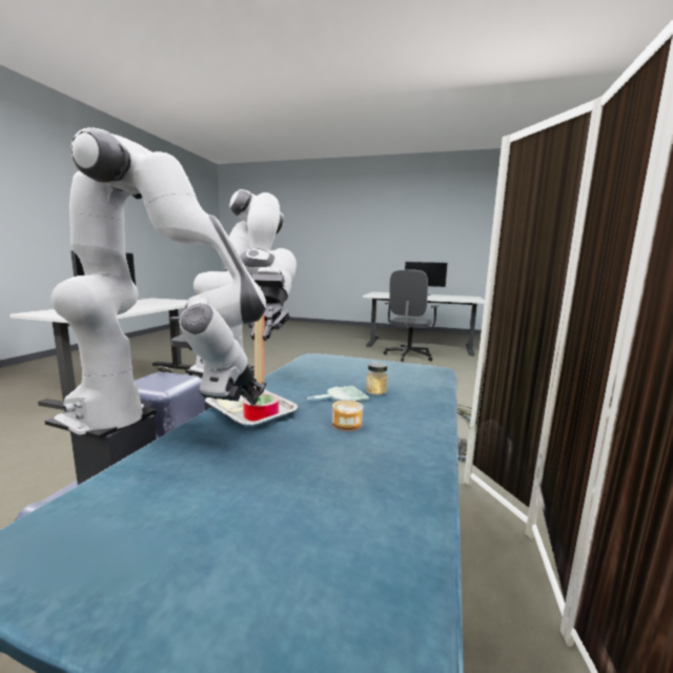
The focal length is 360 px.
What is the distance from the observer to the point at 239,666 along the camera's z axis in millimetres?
391

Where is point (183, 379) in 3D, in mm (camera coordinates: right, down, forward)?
(-528, 147, 1232)

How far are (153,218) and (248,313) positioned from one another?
0.29m

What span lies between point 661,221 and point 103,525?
1.32m

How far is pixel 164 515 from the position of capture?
0.62m

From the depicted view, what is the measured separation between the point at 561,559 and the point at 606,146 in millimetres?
1403

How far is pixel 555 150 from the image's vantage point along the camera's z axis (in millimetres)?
1392

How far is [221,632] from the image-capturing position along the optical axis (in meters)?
0.43

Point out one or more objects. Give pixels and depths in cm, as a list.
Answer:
- metal tray (284, 404): 108.3 cm
- spice jar (376, 383): 119.6 cm

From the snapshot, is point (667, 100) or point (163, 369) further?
point (163, 369)

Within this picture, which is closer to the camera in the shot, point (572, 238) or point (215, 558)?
point (215, 558)

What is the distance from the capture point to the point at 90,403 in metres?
0.89

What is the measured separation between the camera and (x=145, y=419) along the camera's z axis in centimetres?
99.1

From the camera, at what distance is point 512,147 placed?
158.7 cm

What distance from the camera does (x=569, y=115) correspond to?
4.357ft

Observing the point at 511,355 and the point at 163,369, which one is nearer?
the point at 163,369

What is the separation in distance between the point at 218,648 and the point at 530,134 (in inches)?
73.93

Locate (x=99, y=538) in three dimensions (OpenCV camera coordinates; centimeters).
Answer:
(-37.4, 31.9, 56.2)
